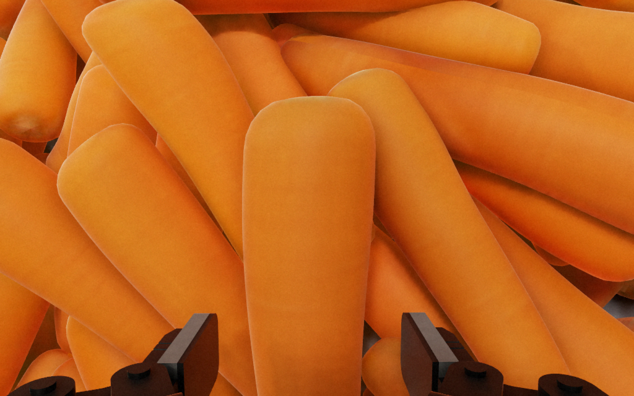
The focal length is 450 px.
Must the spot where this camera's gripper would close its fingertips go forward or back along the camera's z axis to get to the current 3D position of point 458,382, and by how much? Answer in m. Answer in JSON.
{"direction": "back", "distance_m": 0.047}

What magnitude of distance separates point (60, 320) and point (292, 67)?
186 mm

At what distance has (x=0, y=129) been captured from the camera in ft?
0.94

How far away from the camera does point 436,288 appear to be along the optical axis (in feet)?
0.55

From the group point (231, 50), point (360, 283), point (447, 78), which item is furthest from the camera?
point (231, 50)

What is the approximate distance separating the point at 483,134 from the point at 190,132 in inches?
4.33

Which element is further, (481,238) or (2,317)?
(2,317)

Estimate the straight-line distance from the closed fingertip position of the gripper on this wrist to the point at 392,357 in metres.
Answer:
0.04

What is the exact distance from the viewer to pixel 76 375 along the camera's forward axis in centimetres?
22.5

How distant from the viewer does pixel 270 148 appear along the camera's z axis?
0.14m

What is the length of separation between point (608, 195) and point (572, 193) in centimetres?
1.1

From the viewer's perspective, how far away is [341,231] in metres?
0.14

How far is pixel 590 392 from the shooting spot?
0.10 meters

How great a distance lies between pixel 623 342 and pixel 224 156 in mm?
169

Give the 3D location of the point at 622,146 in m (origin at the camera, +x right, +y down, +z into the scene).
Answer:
(0.099, -0.017, 0.147)

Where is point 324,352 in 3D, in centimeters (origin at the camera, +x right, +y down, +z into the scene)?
(0.3, 5.1, 14.8)

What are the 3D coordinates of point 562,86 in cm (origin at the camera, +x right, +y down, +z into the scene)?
(8.9, -4.0, 16.3)

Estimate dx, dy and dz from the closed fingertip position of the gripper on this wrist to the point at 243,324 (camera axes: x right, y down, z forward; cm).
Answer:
(-2.8, 0.5, 3.8)

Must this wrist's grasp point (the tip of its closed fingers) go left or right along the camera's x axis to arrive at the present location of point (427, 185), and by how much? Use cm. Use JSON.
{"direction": "right", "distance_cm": 4.2}

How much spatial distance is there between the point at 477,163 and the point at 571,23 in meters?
0.07

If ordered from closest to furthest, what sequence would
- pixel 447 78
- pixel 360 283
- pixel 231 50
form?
pixel 360 283 < pixel 447 78 < pixel 231 50

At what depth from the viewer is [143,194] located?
16.8 cm

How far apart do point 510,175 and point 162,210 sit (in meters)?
0.13

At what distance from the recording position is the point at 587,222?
0.17 meters

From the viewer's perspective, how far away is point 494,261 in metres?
0.16

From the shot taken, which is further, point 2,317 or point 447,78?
point 2,317
